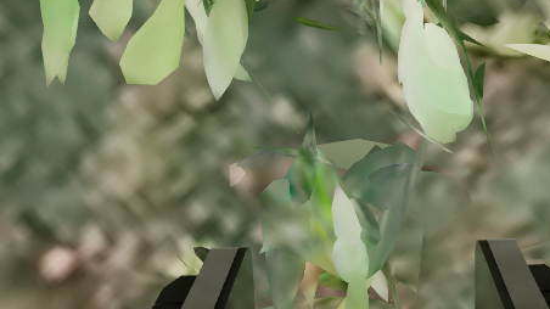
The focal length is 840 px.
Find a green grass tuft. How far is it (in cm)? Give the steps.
Pixel: (382, 214)
Endpoints: (260, 209), (465, 209)
Apparent size = 465 - 260 = 205 px
Real size: about 4.5 cm
Distance = focal length * real size / apparent size = 840 * 4.5 / 205 = 18.4 cm
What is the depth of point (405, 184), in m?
0.176
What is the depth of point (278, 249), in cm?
18.3
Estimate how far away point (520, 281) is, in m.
0.134
